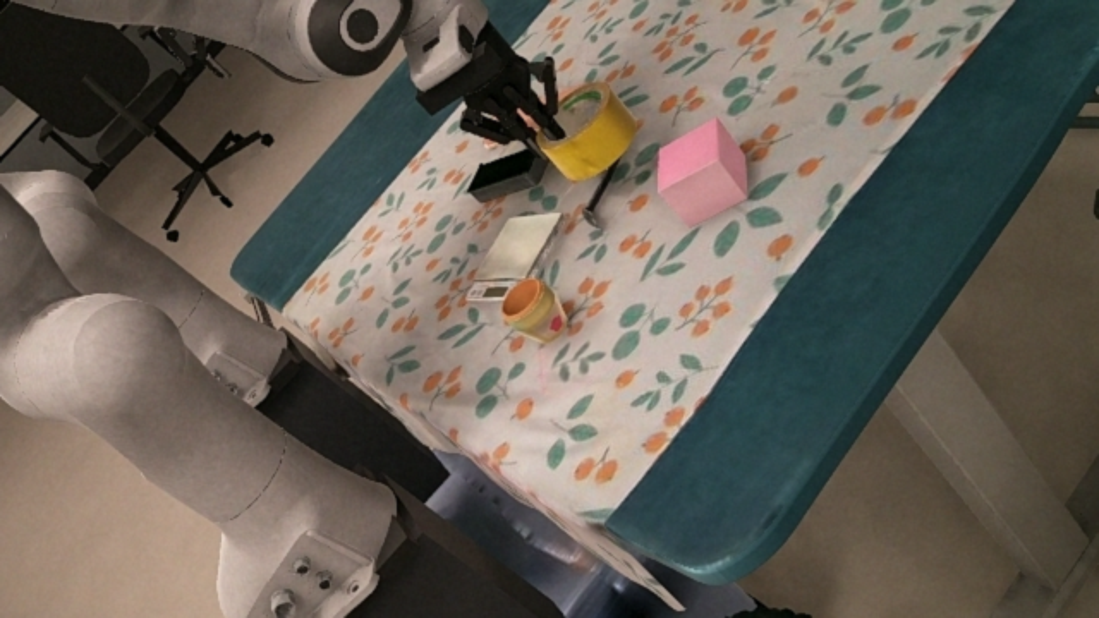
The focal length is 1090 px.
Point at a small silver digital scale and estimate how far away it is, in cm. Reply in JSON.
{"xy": [514, 249], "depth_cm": 128.9}
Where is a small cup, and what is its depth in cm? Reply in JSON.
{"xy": [543, 313], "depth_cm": 111.9}
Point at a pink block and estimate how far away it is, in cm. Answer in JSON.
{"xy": [706, 153], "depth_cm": 107.5}
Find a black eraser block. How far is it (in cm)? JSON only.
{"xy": [505, 170], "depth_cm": 141.0}
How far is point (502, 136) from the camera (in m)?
1.215
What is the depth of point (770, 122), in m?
1.147
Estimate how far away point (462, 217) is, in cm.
146.9
